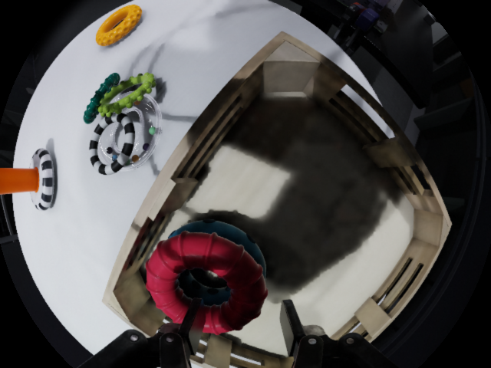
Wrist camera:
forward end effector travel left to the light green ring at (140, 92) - 1.8 centimetres.
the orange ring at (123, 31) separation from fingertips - 34.9 centimetres.
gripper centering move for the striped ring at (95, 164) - Left 13.8 centimetres, up 10.4 centimetres.
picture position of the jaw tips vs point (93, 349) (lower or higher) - Higher.
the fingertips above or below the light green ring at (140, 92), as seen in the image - Below.
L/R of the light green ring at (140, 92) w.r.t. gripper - Left.
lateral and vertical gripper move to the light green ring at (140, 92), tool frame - Left 9.0 centimetres, up 16.6 centimetres.
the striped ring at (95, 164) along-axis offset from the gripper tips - 1.9 centimetres.
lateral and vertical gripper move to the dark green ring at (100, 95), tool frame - Left 13.3 centimetres, up 16.8 centimetres.
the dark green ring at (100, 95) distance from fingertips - 21.5 centimetres.
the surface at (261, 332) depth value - 15.7 centimetres.
